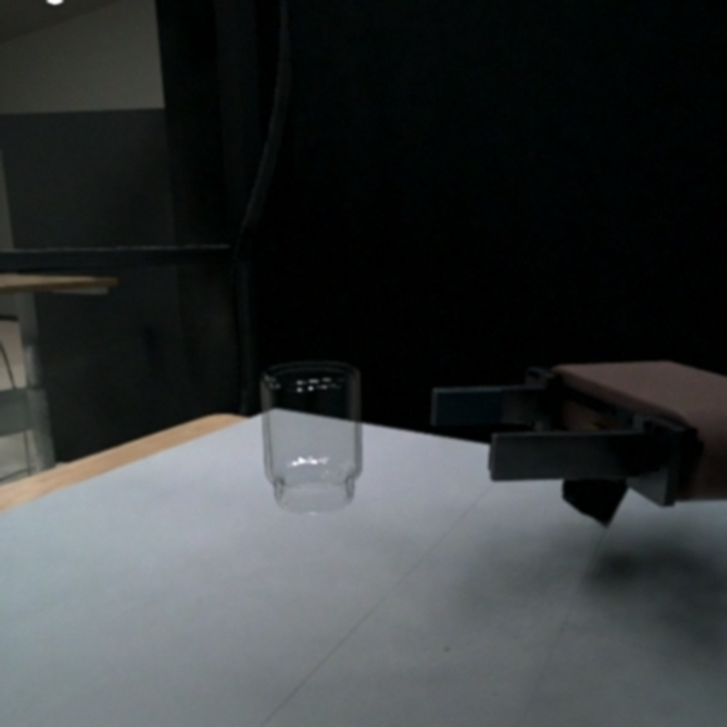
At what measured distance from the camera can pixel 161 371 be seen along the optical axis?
6.927 ft

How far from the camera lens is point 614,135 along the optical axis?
1168 mm

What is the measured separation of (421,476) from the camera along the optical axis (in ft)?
1.646

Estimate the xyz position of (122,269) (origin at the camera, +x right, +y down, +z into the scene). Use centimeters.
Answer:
(-83.9, -32.9, 205.0)

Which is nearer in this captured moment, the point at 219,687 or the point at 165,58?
the point at 219,687

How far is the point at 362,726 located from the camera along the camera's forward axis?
0.242 meters

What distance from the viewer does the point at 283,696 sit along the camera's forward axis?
0.849 ft

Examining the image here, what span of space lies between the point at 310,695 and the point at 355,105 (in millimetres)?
1428

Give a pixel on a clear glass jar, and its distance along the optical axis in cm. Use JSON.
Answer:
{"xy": [300, 469], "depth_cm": 41.8}

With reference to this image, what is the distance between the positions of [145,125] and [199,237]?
27.51 inches

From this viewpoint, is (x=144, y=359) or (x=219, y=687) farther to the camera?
(x=144, y=359)

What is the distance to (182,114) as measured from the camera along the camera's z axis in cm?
142.0

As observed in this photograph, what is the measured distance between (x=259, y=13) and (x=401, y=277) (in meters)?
0.808

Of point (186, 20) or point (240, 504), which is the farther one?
point (186, 20)

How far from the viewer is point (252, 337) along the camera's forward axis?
1.533m

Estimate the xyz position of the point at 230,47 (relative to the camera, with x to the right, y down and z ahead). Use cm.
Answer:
(-31.7, -75.5, 140.5)

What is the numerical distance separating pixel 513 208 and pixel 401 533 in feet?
3.444

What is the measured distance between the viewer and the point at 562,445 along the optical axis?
10.81 inches
